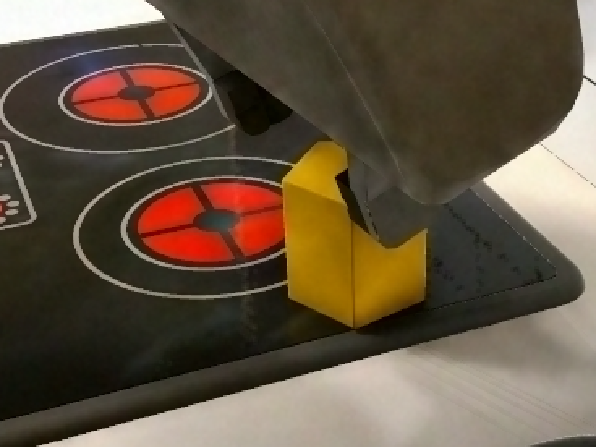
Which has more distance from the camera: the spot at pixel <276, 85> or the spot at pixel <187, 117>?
The spot at pixel <187, 117>.
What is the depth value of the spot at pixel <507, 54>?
~7.5 inches.
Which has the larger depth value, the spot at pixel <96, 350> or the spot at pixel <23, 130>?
The spot at pixel <23, 130>.
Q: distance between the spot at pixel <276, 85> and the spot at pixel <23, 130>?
~8.8 inches.
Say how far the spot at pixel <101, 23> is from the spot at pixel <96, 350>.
~10.6 inches.
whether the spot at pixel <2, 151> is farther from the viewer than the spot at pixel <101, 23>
No.
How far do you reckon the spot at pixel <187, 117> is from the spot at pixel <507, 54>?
~10.4 inches.
